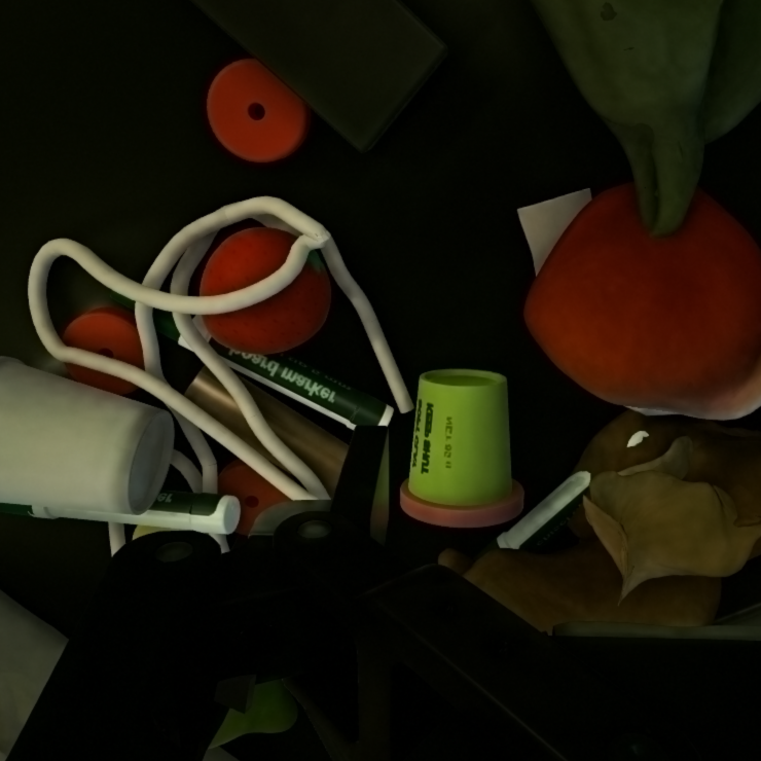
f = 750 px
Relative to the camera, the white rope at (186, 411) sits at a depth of 0.295 m.
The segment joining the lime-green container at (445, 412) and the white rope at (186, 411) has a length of 0.101 m.
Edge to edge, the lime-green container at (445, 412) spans 0.039 m.
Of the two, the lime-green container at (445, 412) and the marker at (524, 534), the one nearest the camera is the lime-green container.
